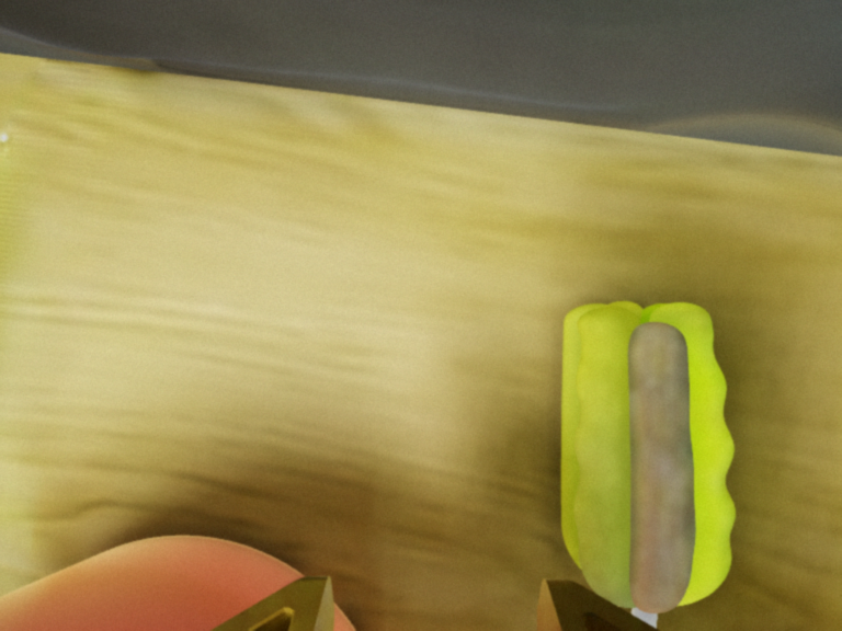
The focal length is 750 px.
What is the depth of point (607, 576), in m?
0.236
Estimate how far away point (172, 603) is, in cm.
20.8
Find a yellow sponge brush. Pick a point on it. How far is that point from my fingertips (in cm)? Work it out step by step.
Where the fingertips would meet: at (433, 594), depth: about 11.8 cm
Yellow sponge brush: at (663, 502), depth: about 22.7 cm
Forward = object depth - fingertip depth = 22.7 - 11.8 = 10.9 cm
Right of the fingertips: about 7.2 cm
Down from the fingertips: about 1.3 cm
Distance = sqrt(forward^2 + right^2 + down^2) = sqrt(10.9^2 + 7.2^2 + 1.3^2) = 13.1 cm
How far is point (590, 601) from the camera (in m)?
0.108
